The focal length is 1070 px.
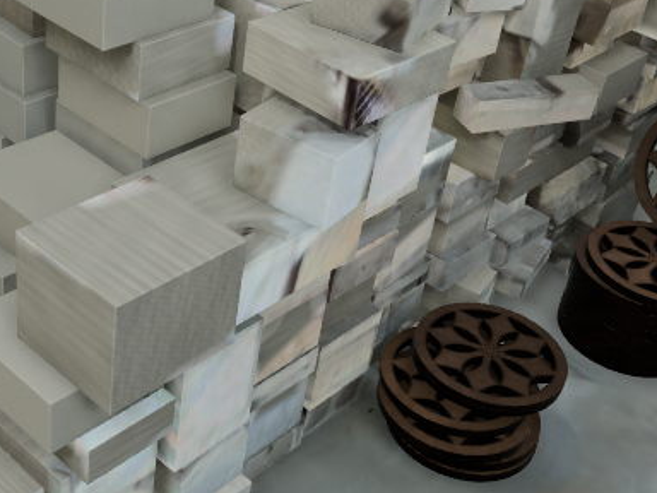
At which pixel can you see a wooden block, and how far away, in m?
(110, 307), 0.573 m

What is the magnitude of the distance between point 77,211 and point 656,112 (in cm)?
72.2

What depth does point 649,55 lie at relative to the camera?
3.526 ft

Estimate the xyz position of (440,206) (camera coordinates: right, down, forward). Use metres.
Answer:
(0.098, -0.035, 0.951)

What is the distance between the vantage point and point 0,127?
83.3 cm

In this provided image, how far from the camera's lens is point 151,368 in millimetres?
625

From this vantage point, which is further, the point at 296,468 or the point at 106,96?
the point at 296,468

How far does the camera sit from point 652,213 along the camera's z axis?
3.234 feet

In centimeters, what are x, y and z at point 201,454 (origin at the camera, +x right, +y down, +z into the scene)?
(-9.1, 14.8, 76.2)

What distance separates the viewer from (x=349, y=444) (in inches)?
36.41

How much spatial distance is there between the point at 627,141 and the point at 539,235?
146mm

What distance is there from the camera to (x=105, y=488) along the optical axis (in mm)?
710

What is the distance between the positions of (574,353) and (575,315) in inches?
1.49

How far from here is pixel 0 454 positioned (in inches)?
27.19

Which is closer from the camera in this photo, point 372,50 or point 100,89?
point 372,50

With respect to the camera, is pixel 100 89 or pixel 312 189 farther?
pixel 100 89

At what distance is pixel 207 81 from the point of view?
764mm

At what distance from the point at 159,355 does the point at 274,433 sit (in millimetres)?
268
